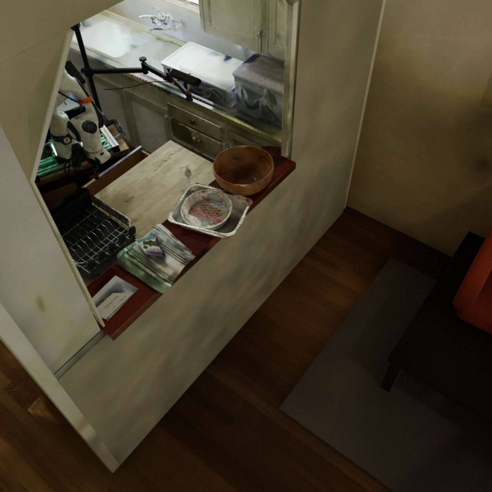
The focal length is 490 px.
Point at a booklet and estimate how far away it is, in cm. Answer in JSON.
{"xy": [116, 294], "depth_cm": 195.6}
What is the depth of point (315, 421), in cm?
269.1
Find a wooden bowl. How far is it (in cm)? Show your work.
Location: (252, 162)
Edges: (212, 170), (273, 170)
Apparent size = 273 - 212 = 61 px
Physical size ≈ 28.4 cm
Depth = focal length * physical size / apparent size = 490 * 28.4 / 61 = 228.1 cm
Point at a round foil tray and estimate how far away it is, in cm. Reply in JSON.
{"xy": [198, 208], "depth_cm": 223.7}
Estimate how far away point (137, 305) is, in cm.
192.2
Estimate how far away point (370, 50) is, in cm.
267.4
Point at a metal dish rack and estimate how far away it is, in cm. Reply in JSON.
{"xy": [117, 215], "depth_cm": 235.0}
